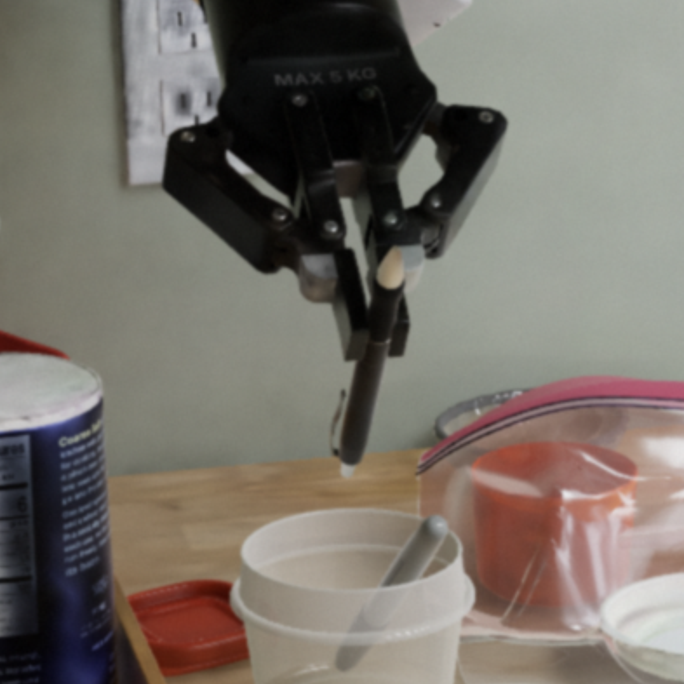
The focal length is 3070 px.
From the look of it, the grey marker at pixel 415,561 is 1.16 m from the camera.
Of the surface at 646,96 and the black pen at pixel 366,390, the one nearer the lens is the black pen at pixel 366,390.
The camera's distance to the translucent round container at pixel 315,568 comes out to 1.25 m.
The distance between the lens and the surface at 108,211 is 1.45 m.
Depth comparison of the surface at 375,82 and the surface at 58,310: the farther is the surface at 58,310.
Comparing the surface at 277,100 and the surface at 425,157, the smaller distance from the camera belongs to the surface at 277,100.
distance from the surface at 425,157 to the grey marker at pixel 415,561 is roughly 0.36 m
